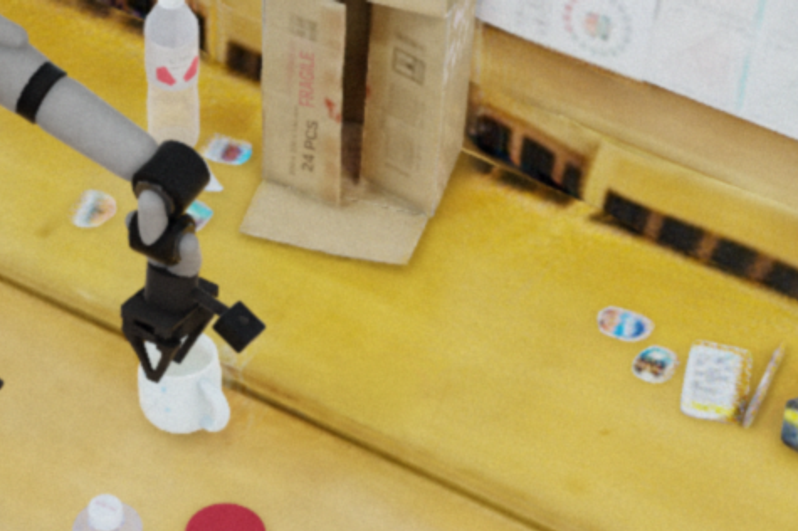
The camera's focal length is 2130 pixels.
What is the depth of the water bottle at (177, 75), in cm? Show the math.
True span ~ 6.3 cm
Opposite edges: (146, 76), (198, 75)
Apparent span = sqrt((198 - 146)**2 + (76 - 75)**2) = 52 px
Depth = focal length * true span / apparent span = 2130 * 6.3 / 52 = 258.1 cm
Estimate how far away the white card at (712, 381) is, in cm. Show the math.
True span ~ 7.3 cm
Opposite edges: (685, 376), (749, 388)
Apparent span = sqrt((749 - 685)**2 + (388 - 376)**2) = 65 px
Depth = focal length * true span / apparent span = 2130 * 7.3 / 65 = 239.2 cm
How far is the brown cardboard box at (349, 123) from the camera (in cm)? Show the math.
True span ~ 25.7 cm
Opposite edges: (262, 114), (463, 135)
Apparent span = sqrt((463 - 262)**2 + (135 - 114)**2) = 202 px
Depth = focal length * true span / apparent span = 2130 * 25.7 / 202 = 271.0 cm
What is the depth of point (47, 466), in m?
2.403
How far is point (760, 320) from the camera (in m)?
2.507
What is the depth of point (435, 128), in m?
2.500
